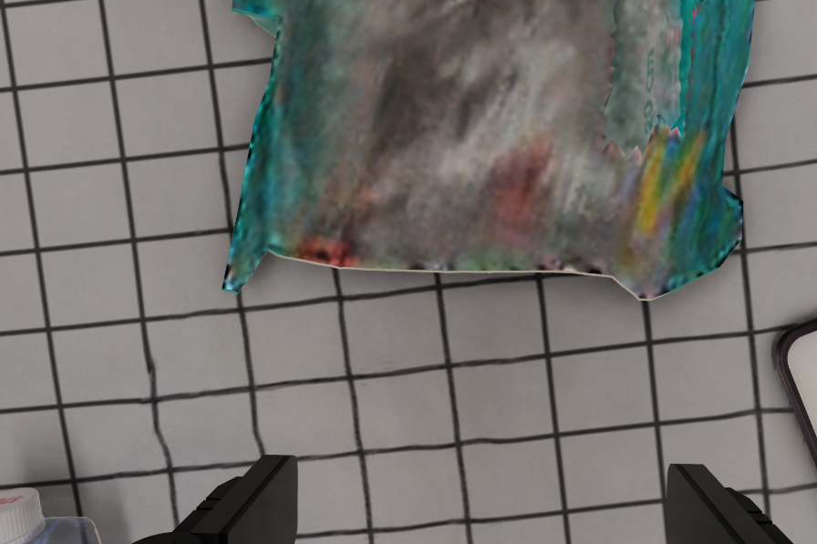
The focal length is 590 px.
Which direction and how far sideways to align the fingertips with the spot at pixel 12,200?
1) left 22.5 cm 2) right 22.5 cm
Answer: 1)
Where does the spot at pixel 615,322 sit laterally compared with the fingertips?
1) left 6.3 cm 2) right 6.3 cm
Answer: 2)
How deep is the spot at pixel 12,200 relative to the fingertips, in the gripper's pointing direction?
1) 2.8 cm 2) 13.6 cm 3) 6.2 cm
Answer: 2)
Vertical misalignment, gripper frame, to the spot at pixel 615,322: how much and which way? Answer in centimeters.
Answer: up 1.7 cm
Up or down, in the image from the gripper's camera, to point the fingers at the spot at pixel 12,200?
1) down 2) up
Answer: 2)
How far must I push the gripper forward so the fingertips line up with the spot at pixel 615,322?
1) 6.6 cm 2) 13.9 cm 3) 1.5 cm 4) 3.1 cm
Answer: 2)
